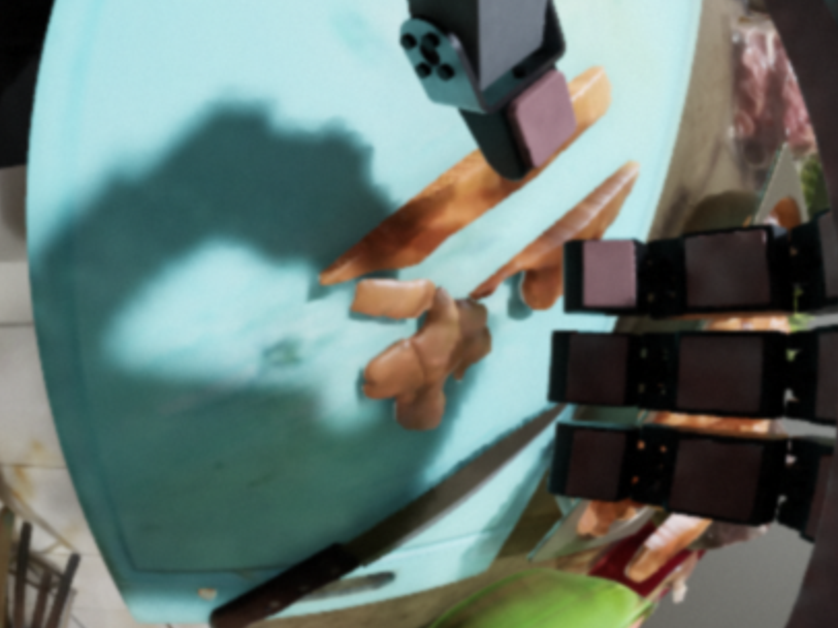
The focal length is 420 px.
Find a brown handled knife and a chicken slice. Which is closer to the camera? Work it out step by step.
Brown handled knife: at (292, 587), depth ≈ 21.6 cm
Chicken slice: at (438, 201), depth ≈ 14.6 cm
Comparison: 14.6 < 21.6
Answer: chicken slice
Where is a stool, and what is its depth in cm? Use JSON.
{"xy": [19, 575], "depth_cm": 81.3}
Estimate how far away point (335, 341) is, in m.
0.174
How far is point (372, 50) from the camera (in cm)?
13.0
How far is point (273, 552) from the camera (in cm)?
21.7
